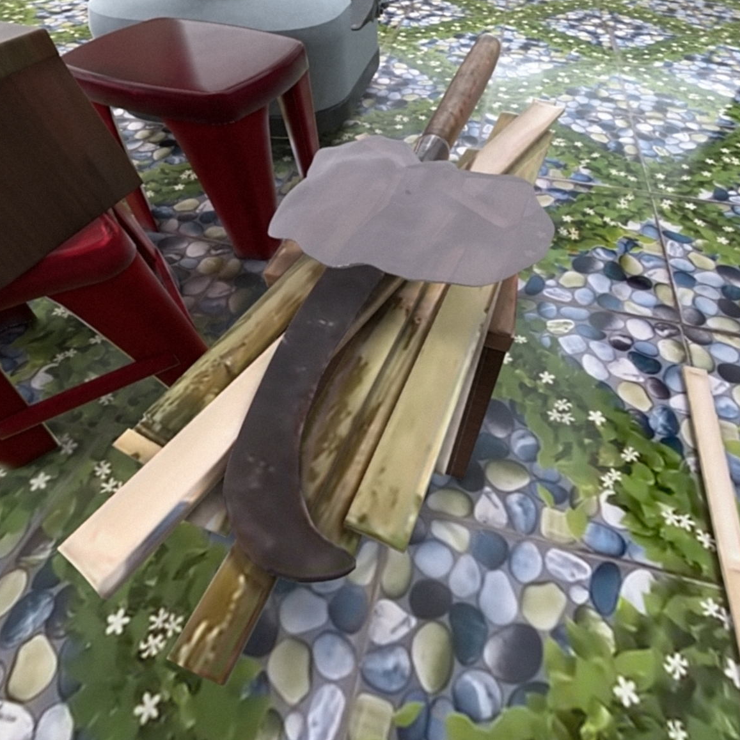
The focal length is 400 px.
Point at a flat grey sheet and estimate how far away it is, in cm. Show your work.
Position in the image: (364, 214)
Edge pixels: (295, 186), (548, 249)
Span in the image = √((548 - 295)² + (249 - 186)²) = 261 px
Physical span ≈ 17.8 cm
Depth = focal length · physical span / span in the image = 400 · 17.8 / 261 = 27.3 cm
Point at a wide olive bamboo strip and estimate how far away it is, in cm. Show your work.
Position in the image: (437, 364)
Edge pixels: (399, 399), (452, 418)
Span in the image = √((452 - 399)² + (418 - 399)²) = 56 px
Physical span ≈ 3.6 cm
Depth = focal length · physical span / span in the image = 400 · 3.6 / 56 = 25.7 cm
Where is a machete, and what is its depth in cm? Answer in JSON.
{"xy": [255, 487], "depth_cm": 21.8}
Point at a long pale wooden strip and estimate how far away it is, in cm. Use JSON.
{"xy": [130, 542], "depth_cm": 20.7}
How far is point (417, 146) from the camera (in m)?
0.378
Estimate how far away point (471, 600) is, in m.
0.433
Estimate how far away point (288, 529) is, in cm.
20.5
